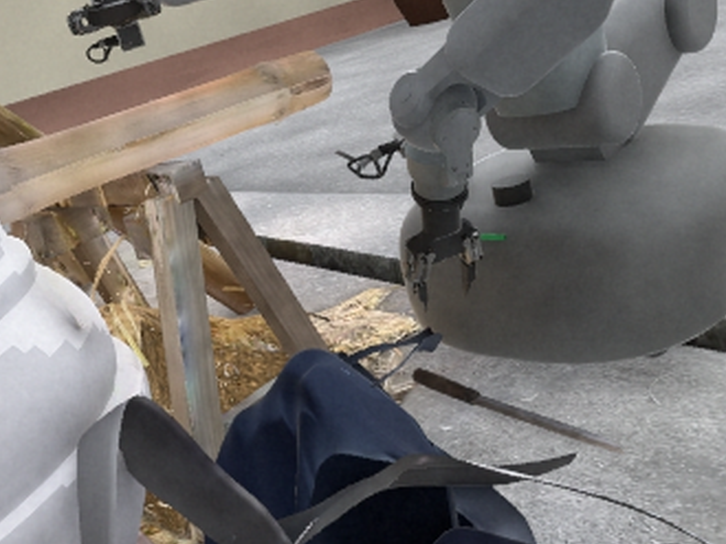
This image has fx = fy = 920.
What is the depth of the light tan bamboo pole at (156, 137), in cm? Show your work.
Physical size ≈ 7.4 cm
Edge pixels: (145, 103), (164, 160)
Apparent size = √((164 − 145)² + (160 − 103)²) = 60 px
Depth = focal length × physical size ÷ apparent size = 920 × 7.4 ÷ 60 = 113.5 cm
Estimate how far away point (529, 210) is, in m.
1.32
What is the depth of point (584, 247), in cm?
123.8
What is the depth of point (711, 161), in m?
1.34
